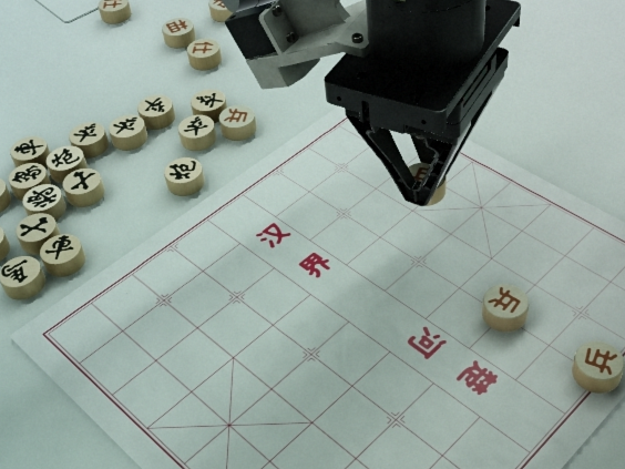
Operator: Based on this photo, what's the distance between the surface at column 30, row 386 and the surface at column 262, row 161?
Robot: Roughly 20.9 centimetres.
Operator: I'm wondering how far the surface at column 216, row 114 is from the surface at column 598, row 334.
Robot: Somewhere around 29.9 centimetres.
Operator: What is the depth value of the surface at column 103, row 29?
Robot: The surface at column 103, row 29 sits about 73.8 centimetres away.
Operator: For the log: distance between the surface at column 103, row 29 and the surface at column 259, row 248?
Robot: About 28.7 centimetres, straight-line.
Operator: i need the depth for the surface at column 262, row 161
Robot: Around 61.0 centimetres.
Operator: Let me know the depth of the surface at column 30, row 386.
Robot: It's 50.0 centimetres away.
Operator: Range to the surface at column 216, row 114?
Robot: Its depth is about 63.9 centimetres.
